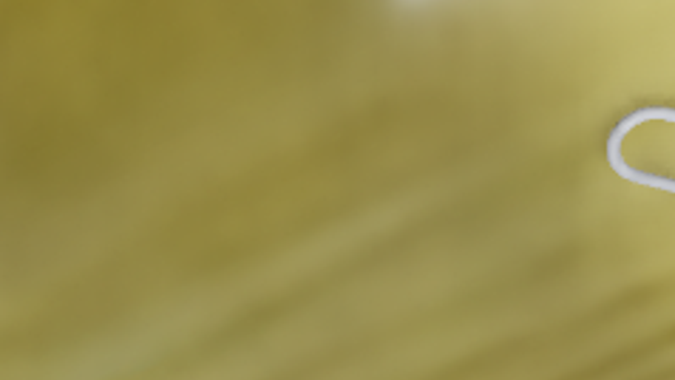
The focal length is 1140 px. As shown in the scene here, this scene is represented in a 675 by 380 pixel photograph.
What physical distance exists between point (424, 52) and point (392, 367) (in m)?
0.035

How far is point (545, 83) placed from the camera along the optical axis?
0.105 meters

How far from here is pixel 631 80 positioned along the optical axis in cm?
10.6

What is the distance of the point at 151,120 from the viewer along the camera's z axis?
0.341ft

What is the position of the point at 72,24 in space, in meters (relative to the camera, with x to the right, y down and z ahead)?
(-0.023, -0.015, 0.099)

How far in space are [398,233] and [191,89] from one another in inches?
0.99

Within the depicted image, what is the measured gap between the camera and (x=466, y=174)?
109mm

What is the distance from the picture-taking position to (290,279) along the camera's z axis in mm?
113

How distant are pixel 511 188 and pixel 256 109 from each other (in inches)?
1.02

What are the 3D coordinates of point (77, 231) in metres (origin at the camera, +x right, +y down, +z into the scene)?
(-0.025, 0.004, 0.109)

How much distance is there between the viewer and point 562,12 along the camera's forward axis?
10.2 centimetres

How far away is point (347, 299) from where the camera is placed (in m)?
0.115

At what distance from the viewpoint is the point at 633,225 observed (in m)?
0.113

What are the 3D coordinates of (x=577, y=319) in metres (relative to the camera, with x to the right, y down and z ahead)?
(0.024, 0.013, 0.118)

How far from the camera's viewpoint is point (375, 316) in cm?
11.6
